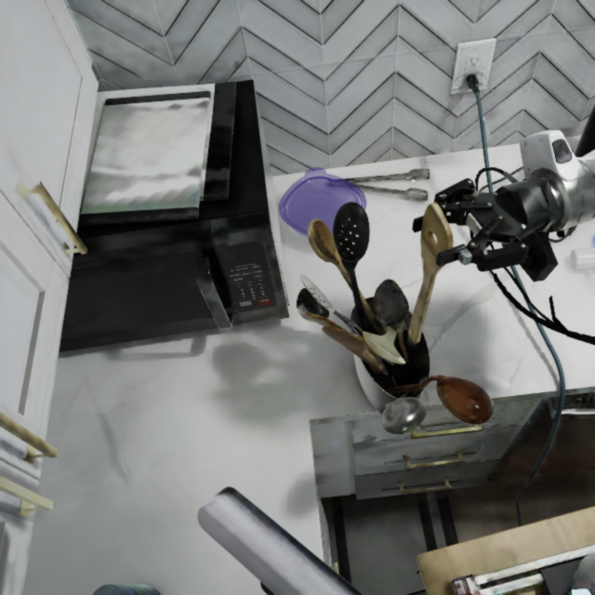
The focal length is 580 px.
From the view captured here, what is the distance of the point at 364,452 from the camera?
1.36 metres

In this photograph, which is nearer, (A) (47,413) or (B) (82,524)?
(A) (47,413)

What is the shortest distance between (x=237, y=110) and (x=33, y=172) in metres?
0.42

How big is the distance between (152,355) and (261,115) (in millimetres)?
571

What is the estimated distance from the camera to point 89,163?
40.03 inches

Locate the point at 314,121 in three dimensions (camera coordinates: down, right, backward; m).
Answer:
(-0.396, 0.039, -1.295)

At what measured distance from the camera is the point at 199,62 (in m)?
1.15

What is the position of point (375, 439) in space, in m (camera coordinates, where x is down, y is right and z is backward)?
(0.316, 0.173, -1.285)

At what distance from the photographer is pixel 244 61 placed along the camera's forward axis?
115.3cm

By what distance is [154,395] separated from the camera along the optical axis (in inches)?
45.19

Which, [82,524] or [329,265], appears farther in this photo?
[329,265]

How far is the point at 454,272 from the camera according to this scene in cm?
122.9

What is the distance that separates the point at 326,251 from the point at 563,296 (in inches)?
21.03

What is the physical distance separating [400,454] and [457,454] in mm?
139

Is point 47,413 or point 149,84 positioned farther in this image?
point 149,84

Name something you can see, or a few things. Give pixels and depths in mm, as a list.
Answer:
- flat rectangular slab (135, 145): 1015 mm
- drawer (482, 450): 1434 mm
- black slotted spoon (346, 255): 939 mm
- wooden spatula (445, 238): 702 mm
- dark teal cable (541, 329): 1098 mm

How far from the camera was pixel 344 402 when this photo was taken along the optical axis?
3.613 feet

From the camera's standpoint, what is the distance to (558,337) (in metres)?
1.13
